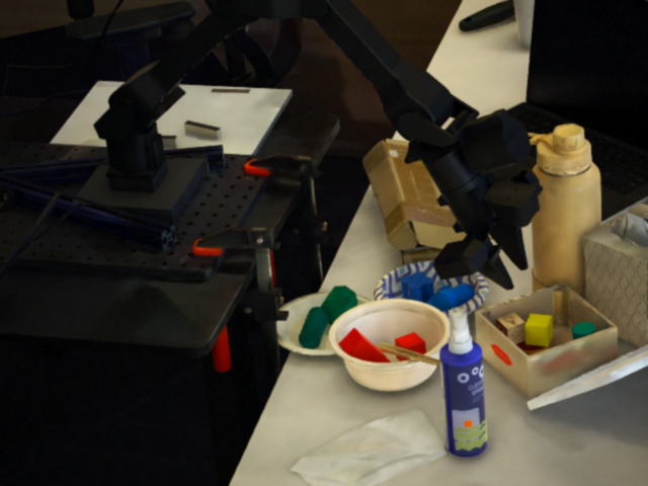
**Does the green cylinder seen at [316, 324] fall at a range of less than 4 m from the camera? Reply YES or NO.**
YES

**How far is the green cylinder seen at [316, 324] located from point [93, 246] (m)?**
0.31 m

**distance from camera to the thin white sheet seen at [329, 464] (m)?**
2.68 m

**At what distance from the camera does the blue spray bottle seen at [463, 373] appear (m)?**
2.61 m

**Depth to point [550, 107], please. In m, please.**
3.41 m

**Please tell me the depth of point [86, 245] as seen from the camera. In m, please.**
2.88 m

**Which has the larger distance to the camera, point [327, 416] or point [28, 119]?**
Point [28, 119]

